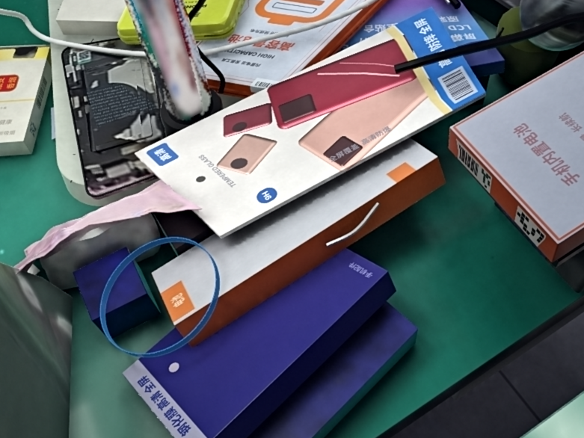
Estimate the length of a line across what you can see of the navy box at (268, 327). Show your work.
Real span ≈ 14.5 cm
Edge pixels: (164, 425), (351, 250)
Span in pixels = sqrt((351 - 164)^2 + (425 - 250)^2) = 256 px
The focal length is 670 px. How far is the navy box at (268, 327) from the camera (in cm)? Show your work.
Distance from the camera = focal length * real span / span in pixels = 670 * 14.5 / 256 = 37.9 cm
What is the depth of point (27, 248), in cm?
46.4
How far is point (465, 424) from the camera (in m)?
1.112
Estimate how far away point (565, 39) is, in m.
0.445
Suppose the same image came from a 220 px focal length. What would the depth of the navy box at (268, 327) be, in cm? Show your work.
Distance from the camera = focal length * real span / span in pixels = 220 * 14.5 / 256 = 12.5 cm
